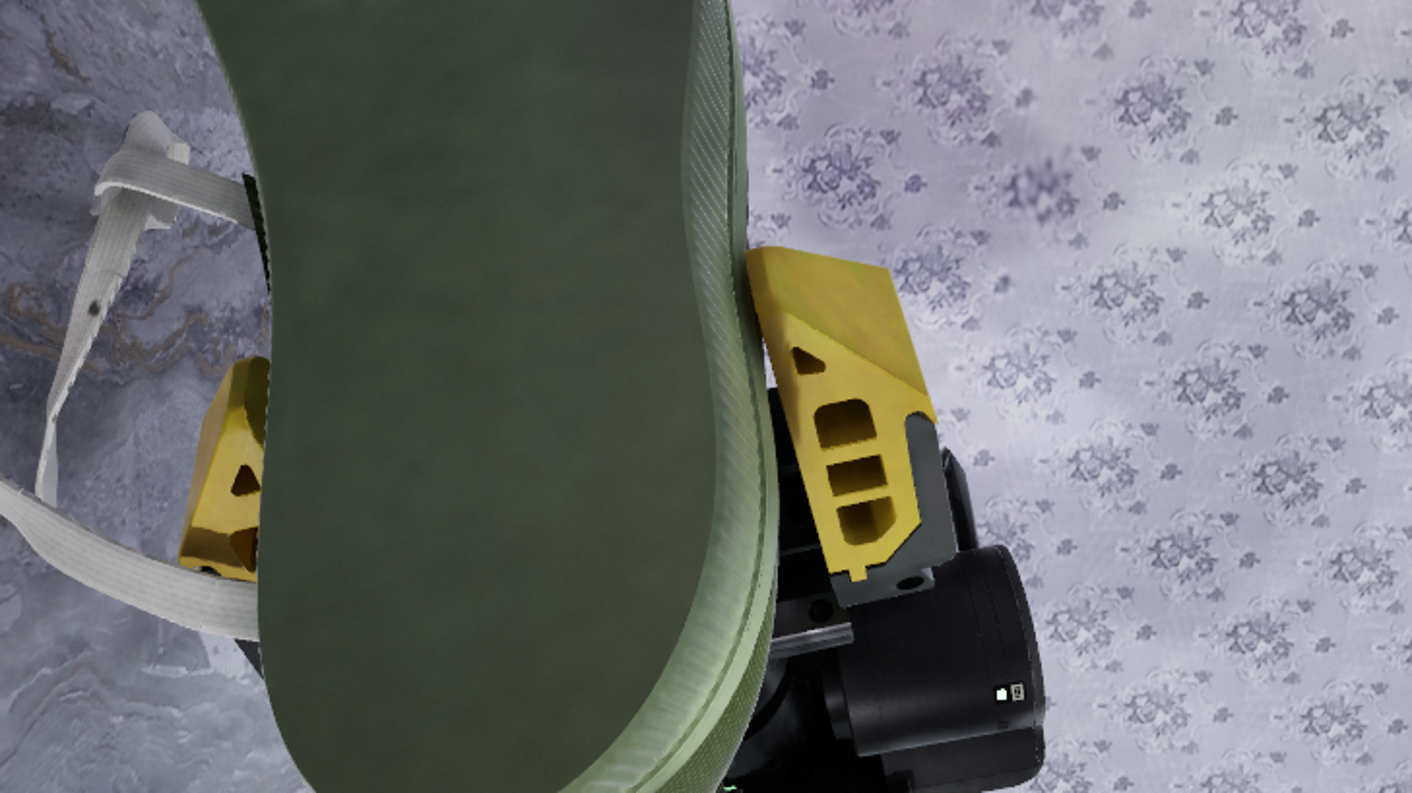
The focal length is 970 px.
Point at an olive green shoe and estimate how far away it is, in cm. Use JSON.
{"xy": [590, 474], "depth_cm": 13.1}
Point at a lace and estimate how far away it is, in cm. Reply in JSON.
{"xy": [45, 536], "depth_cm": 16.5}
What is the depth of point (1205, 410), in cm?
65.4
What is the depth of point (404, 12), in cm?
16.5
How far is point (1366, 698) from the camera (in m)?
0.697
